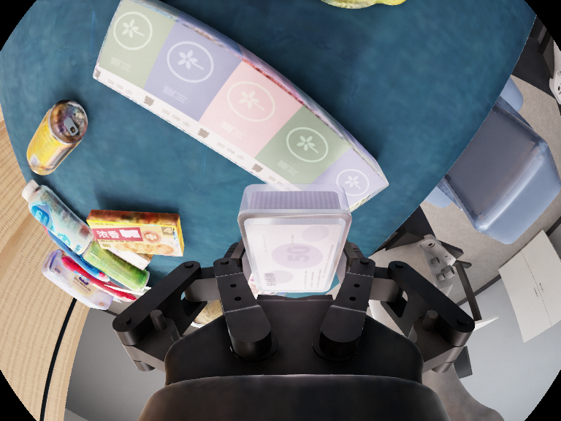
**Question:** Which one is closer up, the long box @ 202,69 or point 354,90? Reply in plain English.
**Answer:** Of the long box @ 202,69 and point 354,90, the one in front from the camera's view is the long box @ 202,69.

**Question:** What's the depth of the light blue bottle @ 78,232 in this frame? Reply in plain English.
**Answer:** Relative to the camera, the light blue bottle @ 78,232 sits at a depth of 28.8 centimeters.

**Question:** How far off is point 381,108 from whoever took this picture? Reply in plain English.
**Answer:** Looking through the camera, point 381,108 is about 17.9 centimeters away.

